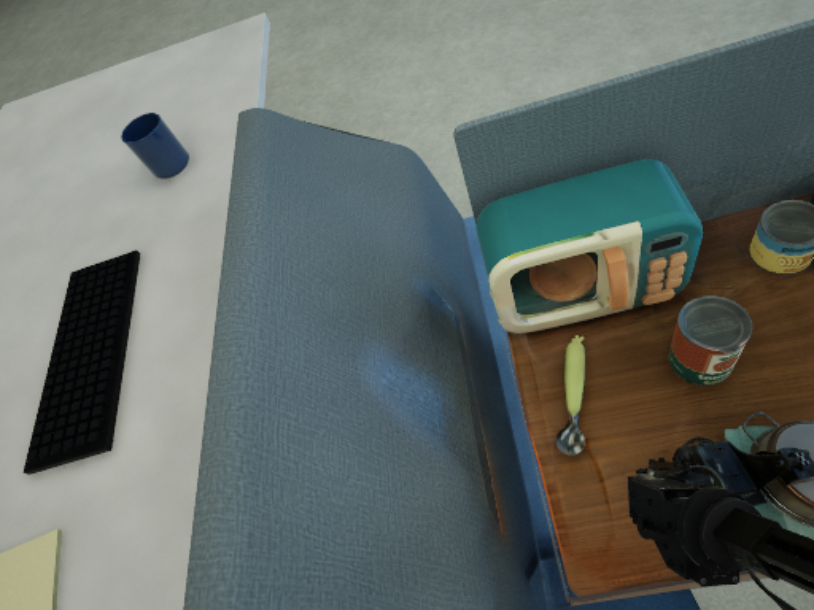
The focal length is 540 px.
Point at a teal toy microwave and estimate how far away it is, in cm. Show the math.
Location: (635, 242)
Opposite edges: (486, 271), (699, 218)
Apparent size = sqrt((699 - 486)^2 + (271 - 218)^2) = 219 px
True size: about 22.0 cm
Distance = focal length * true size / apparent size = 540 * 22.0 / 219 = 54.2 cm
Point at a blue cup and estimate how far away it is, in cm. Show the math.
Location: (164, 143)
Opposite edges: (140, 161), (172, 132)
Apparent size = sqrt((172 - 140)^2 + (161 - 132)^2) = 43 px
True size: about 8.0 cm
Distance = focal length * true size / apparent size = 540 * 8.0 / 43 = 100.5 cm
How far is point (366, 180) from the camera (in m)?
0.848
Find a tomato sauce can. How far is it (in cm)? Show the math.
Location: (717, 321)
Opposite edges: (685, 379), (728, 298)
Apparent size = sqrt((728 - 685)^2 + (379 - 298)^2) = 92 px
True size: about 10.2 cm
Distance = focal length * true size / apparent size = 540 * 10.2 / 92 = 59.9 cm
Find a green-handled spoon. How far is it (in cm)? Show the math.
Location: (573, 382)
Opposite edges: (569, 343), (569, 455)
Apparent size = 455 - 343 = 112 px
True size: about 13.5 cm
Distance = focal length * true size / apparent size = 540 * 13.5 / 112 = 65.1 cm
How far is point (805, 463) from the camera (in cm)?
44.5
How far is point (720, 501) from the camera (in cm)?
33.8
